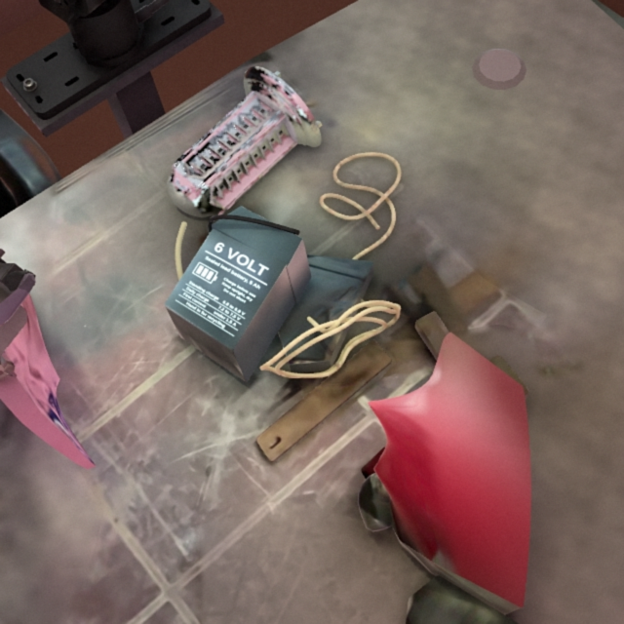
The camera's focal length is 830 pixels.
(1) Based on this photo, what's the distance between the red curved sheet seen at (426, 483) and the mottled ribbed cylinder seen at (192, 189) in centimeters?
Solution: 33.2 cm.
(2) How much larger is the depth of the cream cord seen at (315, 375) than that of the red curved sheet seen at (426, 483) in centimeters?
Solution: 12.6 cm.
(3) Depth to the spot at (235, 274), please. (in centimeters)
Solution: 63.2 cm.
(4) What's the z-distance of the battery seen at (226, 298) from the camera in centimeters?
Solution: 62.8 cm.
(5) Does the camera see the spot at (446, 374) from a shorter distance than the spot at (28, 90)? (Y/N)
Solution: Y.
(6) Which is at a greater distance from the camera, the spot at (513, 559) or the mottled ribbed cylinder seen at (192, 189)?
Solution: The mottled ribbed cylinder seen at (192, 189).
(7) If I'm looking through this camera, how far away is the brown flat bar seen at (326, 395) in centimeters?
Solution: 65.6 cm.
